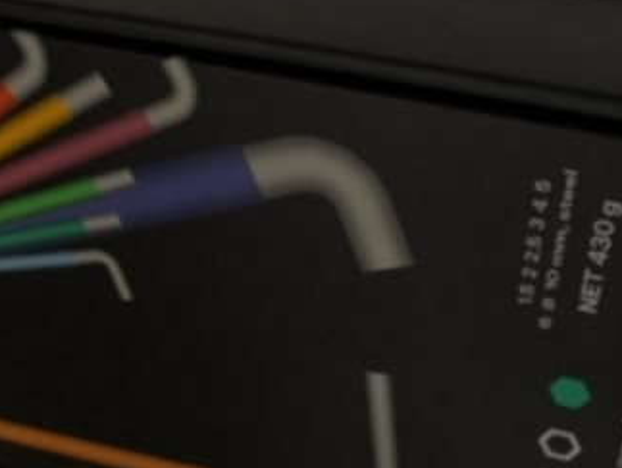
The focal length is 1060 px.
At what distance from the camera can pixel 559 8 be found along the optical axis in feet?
0.456

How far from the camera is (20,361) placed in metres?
0.179

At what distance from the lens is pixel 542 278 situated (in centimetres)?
13.2

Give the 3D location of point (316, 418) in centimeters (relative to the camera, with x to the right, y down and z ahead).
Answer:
(0.1, 2.8, 15.9)

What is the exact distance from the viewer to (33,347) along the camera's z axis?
176 millimetres

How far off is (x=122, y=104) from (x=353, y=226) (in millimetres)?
35

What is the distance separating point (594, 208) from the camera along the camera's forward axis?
0.125m

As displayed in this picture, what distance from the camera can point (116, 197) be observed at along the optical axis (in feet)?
0.498

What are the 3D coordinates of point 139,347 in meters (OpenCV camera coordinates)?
(-0.027, 0.018, 0.166)

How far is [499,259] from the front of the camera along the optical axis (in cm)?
13.3

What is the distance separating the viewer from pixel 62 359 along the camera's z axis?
0.175 m

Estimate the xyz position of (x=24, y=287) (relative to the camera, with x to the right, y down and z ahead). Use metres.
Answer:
(-0.046, 0.009, 0.169)

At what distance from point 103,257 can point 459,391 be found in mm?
56

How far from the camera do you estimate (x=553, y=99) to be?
12.0 cm
